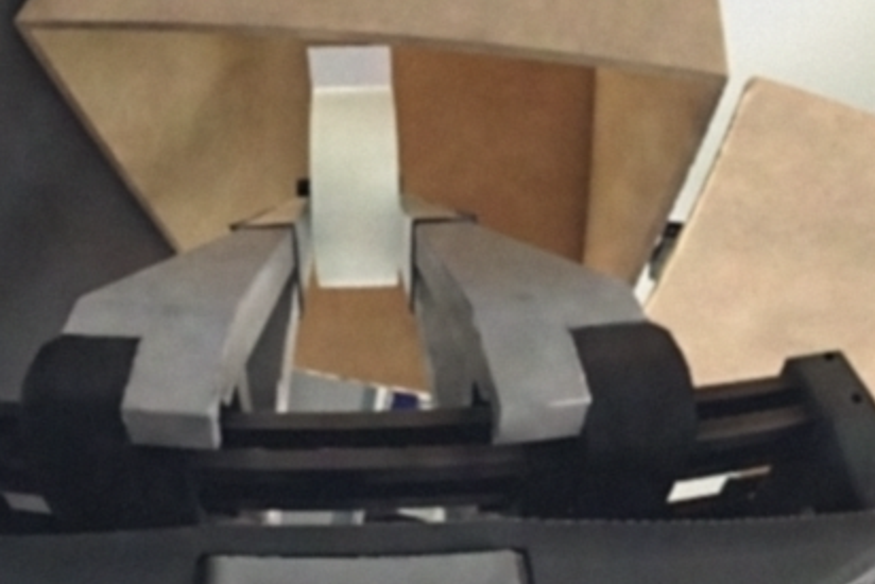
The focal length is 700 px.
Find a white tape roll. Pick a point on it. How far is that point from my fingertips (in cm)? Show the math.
Where the fingertips would meet: pixel (354, 210), depth ≈ 16.6 cm
White tape roll: pixel (359, 130), depth ≈ 15.4 cm
Forward = object depth − fingertip depth = 15.4 − 16.6 = -1.2 cm
Right of the fingertips ≈ 0.1 cm
Down from the fingertips ≈ -1.8 cm
Distance = √(forward² + right² + down²) = √((-1.2)² + 0.1² + (-1.8)²) = 2.2 cm
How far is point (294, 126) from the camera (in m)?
0.266
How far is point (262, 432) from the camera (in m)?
0.087
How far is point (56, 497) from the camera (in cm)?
8.2
